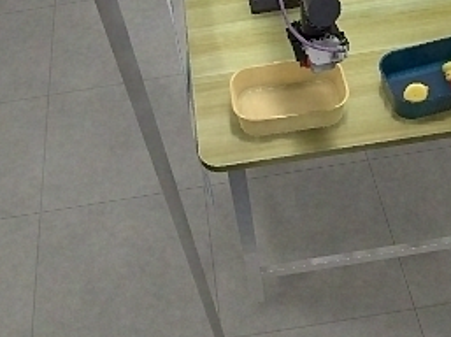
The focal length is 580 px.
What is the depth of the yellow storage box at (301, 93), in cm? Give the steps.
Real size ≈ 24.4 cm
Endpoints: (232, 104), (347, 87)
Apparent size = √((347 − 232)² + (104 − 87)²) = 116 px
Depth = focal length × real size / apparent size = 580 × 24.4 / 116 = 122.0 cm
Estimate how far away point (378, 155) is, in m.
2.12
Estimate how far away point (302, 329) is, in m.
1.79
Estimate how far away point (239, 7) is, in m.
1.47
